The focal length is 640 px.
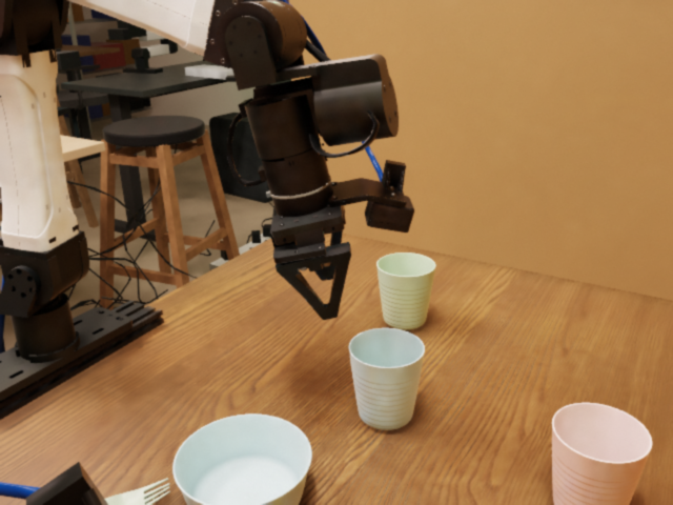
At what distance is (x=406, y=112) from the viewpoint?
102.0cm

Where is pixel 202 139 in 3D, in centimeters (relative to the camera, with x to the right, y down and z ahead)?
(-48.7, -41.1, 233.9)

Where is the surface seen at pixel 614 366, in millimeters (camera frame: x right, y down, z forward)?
(327, 134, 756)

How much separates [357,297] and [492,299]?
0.194 meters

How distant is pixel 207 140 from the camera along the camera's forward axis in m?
2.360

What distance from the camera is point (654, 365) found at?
0.757m

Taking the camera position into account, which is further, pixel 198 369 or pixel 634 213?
pixel 634 213

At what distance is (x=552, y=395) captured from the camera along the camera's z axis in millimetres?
707

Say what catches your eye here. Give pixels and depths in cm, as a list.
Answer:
- pink cup [583,466]: 49.9 cm

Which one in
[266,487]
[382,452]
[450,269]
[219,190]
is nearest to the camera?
[266,487]

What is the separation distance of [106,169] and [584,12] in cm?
180.2

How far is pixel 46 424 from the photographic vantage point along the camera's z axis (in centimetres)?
67.5

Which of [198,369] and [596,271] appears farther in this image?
[596,271]

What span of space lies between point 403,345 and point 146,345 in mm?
343

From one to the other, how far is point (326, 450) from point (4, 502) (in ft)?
0.962

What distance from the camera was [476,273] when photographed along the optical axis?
3.284 ft

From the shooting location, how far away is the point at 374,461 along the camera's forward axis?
0.615 meters

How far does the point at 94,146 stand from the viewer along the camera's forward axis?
1884 millimetres
